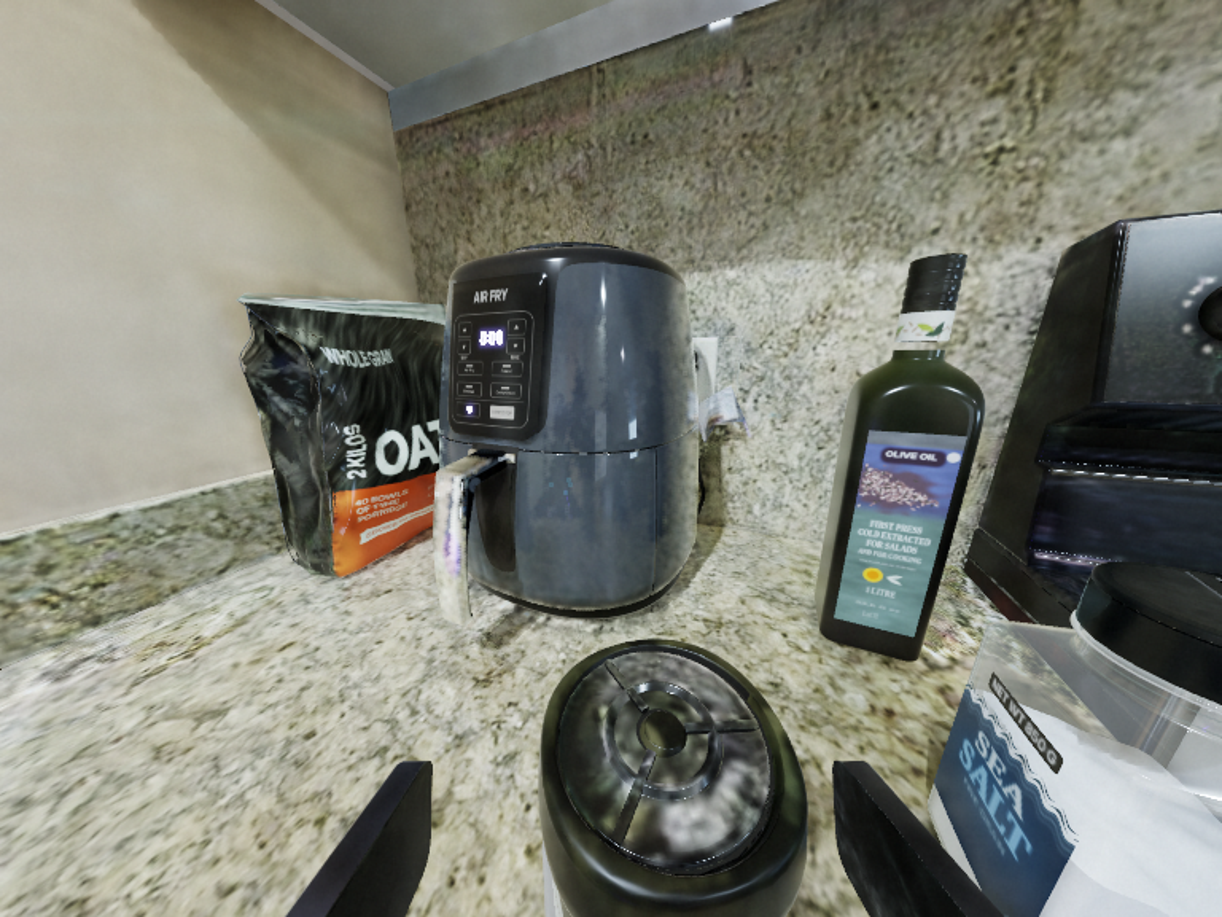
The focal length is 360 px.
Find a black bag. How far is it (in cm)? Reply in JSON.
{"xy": [347, 405], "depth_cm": 41.1}
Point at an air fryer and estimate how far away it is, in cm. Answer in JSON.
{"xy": [626, 325], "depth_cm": 27.6}
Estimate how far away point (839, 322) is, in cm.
41.1
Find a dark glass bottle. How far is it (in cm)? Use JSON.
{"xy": [885, 570], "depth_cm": 28.2}
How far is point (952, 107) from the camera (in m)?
0.34
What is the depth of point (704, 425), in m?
0.47
